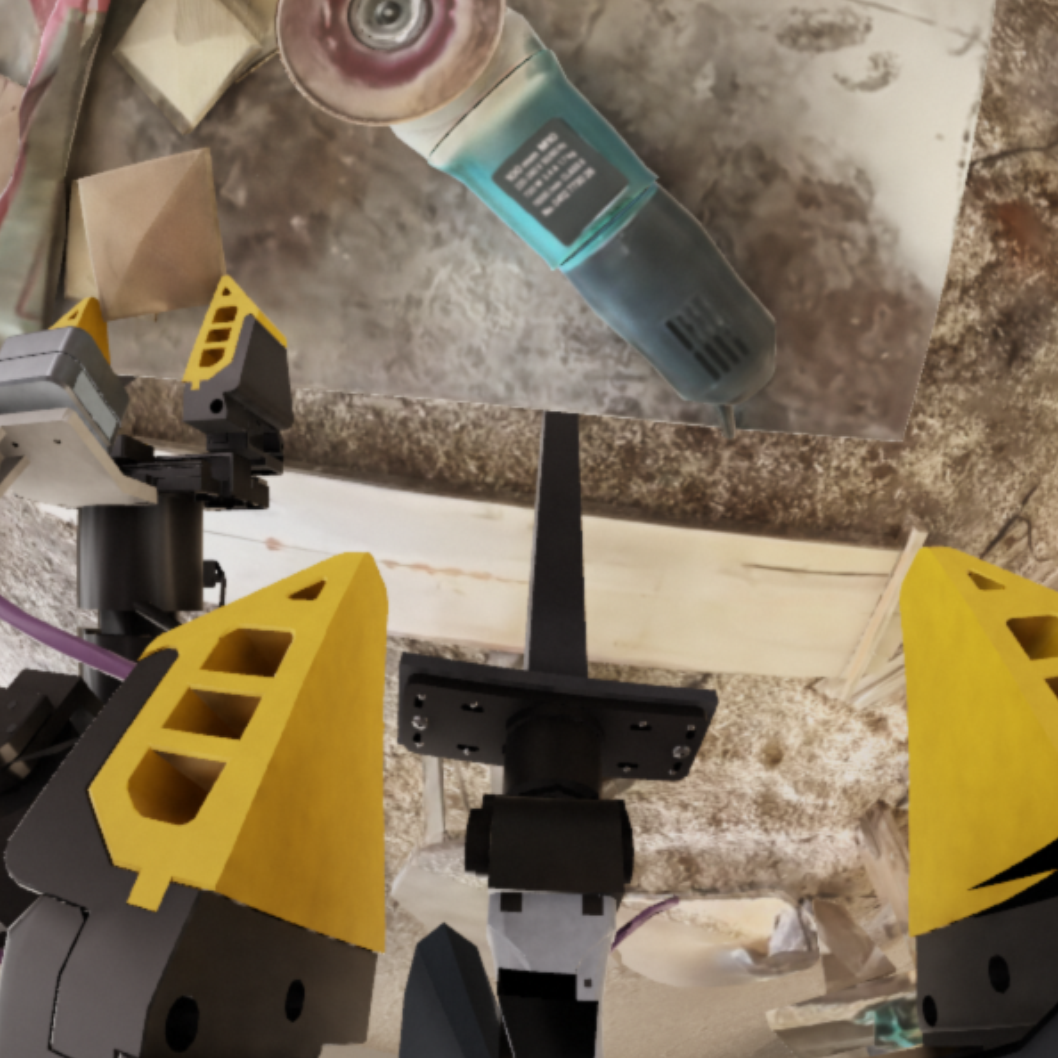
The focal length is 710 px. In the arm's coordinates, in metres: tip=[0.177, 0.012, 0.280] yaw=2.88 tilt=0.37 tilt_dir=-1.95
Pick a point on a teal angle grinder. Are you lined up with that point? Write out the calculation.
Teal angle grinder: pixel (403, 4)
Spot straight below the gripper: (600, 284)
Error right in the picture ≈ -0.070 m
Error up in the picture ≈ 0.116 m
Picture right, in the arm's axes = (cos(yaw), sin(yaw)) = (cos(2.88), sin(2.88)) = (-0.966, 0.259)
Picture up, in the arm's axes = (-sin(yaw), cos(yaw)) = (-0.259, -0.966)
Move = error right × picture right + error up × picture up = -0.070 × (-0.966, 0.259) + 0.116 × (-0.259, -0.966) = (0.038, -0.130) m
Target = tip + move = (0.177, 0.012) + (0.038, -0.130) = (0.215, -0.118) m
Distance to move = √(0.038² + (-0.130)²) = 0.135 m
Lined up (within 0.02 m)? 0.135 ≥ 0.02, so no
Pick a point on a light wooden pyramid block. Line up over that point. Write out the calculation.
Light wooden pyramid block: pixel (182, 41)
Spot straight below the gripper: (600, 284)
Error right in the picture ≈ -0.202 m
Error up in the picture ≈ 0.130 m
Picture right, in the arm's axes = (cos(yaw), sin(yaw)) = (cos(2.88), sin(2.88)) = (-0.966, 0.259)
Picture up, in the arm's axes = (-sin(yaw), cos(yaw)) = (-0.259, -0.966)
Move = error right × picture right + error up × picture up = -0.202 × (-0.966, 0.259) + 0.130 × (-0.259, -0.966) = (0.161, -0.178) m
Target = tip + move = (0.177, 0.012) + (0.161, -0.178) = (0.338, -0.166) m
Distance to move = √(0.161² + (-0.178)²) = 0.240 m
Lined up to begin with (within 0.02 m)? 0.240 ≥ 0.02, so no
